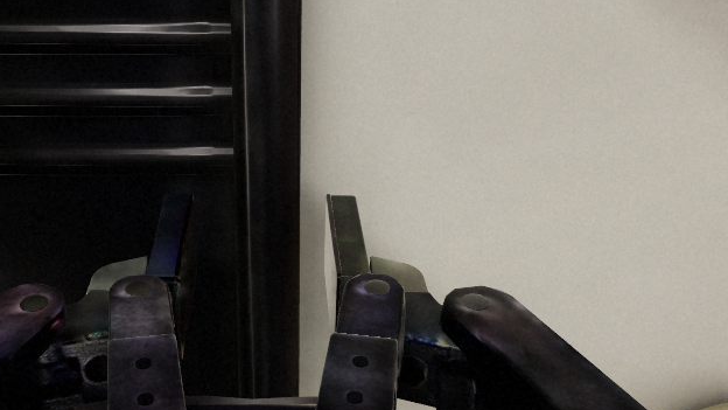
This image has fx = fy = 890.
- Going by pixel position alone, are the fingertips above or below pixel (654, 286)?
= above
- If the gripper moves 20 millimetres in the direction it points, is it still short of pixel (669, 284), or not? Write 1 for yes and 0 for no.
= 1
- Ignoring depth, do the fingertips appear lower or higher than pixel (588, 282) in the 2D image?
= higher
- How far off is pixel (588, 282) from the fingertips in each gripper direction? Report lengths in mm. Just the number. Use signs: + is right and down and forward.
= [95, 35, 32]
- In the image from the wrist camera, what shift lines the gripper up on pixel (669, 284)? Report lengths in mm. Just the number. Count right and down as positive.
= [119, 36]
